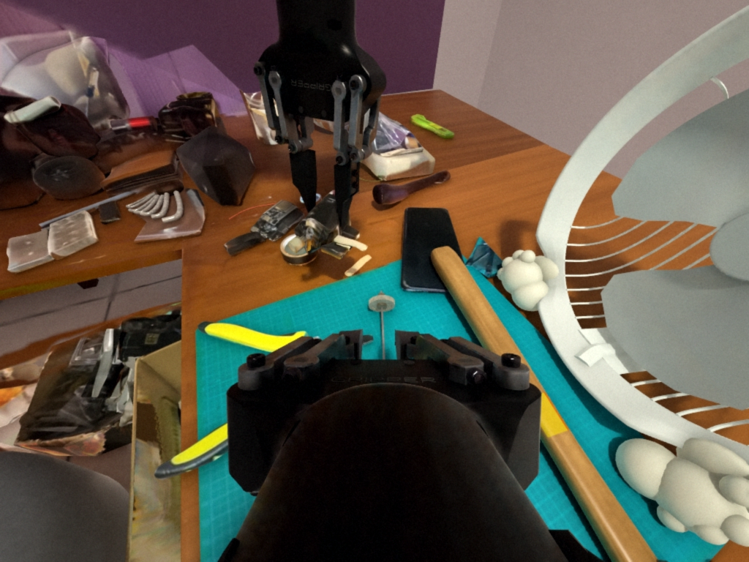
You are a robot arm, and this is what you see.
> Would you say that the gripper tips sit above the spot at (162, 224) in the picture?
No.
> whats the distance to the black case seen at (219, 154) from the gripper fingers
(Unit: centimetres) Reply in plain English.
The gap between the jaw tips and the black case seen at (219, 154) is about 37.2cm.
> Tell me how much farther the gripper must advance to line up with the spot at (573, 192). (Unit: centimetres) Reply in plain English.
For the fingertips to be even with the spot at (573, 192), the arm must advance 6.4cm.
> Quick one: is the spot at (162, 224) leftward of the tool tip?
yes
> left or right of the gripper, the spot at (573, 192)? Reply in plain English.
Compared with the jaws, the spot at (573, 192) is off to the right.
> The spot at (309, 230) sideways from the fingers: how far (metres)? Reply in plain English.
The side-to-side move that centers the gripper on the spot at (309, 230) is 0.058m left.
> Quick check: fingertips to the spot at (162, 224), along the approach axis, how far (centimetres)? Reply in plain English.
The remaining forward travel before the fingers are even with the spot at (162, 224) is 19.8cm.
